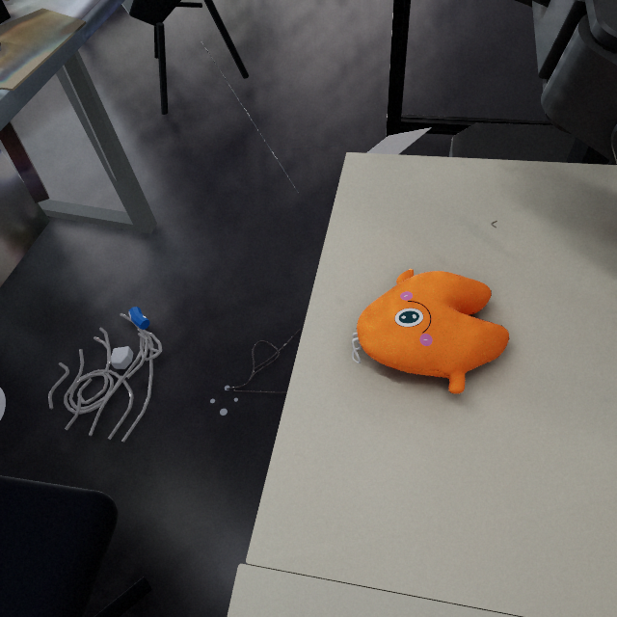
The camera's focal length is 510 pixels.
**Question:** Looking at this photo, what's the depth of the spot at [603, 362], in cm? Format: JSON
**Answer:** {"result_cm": 38.0}

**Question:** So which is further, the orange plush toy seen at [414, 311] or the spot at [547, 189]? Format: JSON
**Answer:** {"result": "spot at [547, 189]"}

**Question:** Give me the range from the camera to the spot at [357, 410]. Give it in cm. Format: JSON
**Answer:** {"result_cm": 37.4}

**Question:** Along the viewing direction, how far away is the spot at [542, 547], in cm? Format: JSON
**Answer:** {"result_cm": 31.4}

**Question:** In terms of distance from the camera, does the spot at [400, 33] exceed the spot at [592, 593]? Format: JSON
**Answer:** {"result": true}

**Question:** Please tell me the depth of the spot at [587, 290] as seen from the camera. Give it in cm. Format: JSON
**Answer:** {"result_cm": 41.7}

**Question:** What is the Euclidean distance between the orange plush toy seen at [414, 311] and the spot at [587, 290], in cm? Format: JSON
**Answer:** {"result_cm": 16.3}

